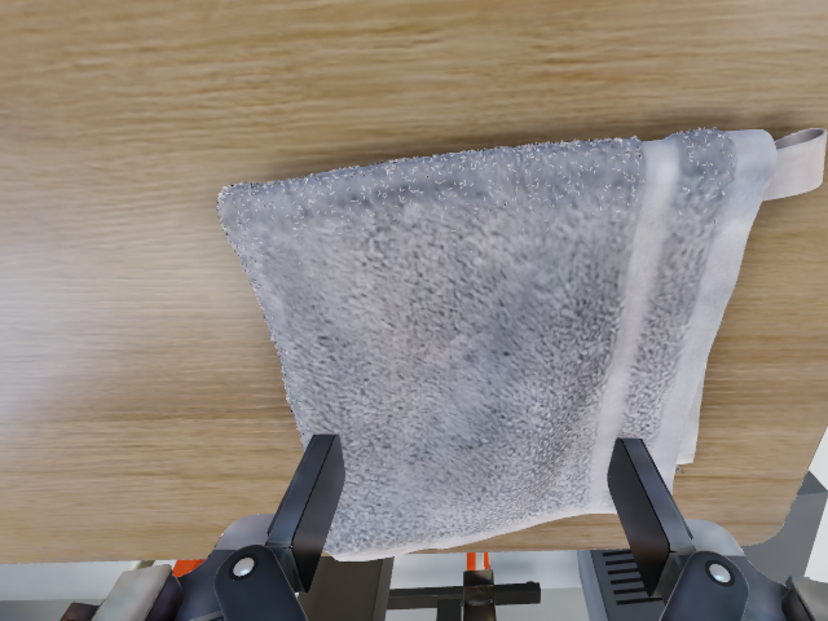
Q1. teleop check: sideways distance from claw to the gray towel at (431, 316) (cm)?
A1. 1.7 centimeters left

Q2. teleop check: sideways distance from claw to the surface at (58, 96) (cm)?
A2. 13.9 centimeters left

Q3. teleop check: sideways distance from claw to the surface at (374, 396) (cm)?
A3. 4.1 centimeters left

Q4. teleop check: sideways distance from claw to the surface at (708, 78) (cm)?
A4. 7.5 centimeters right

Q5. How far up or down in the gripper frame must the TCP shift to be aligned with the gray towel (cm)?
A5. 3.3 centimeters up

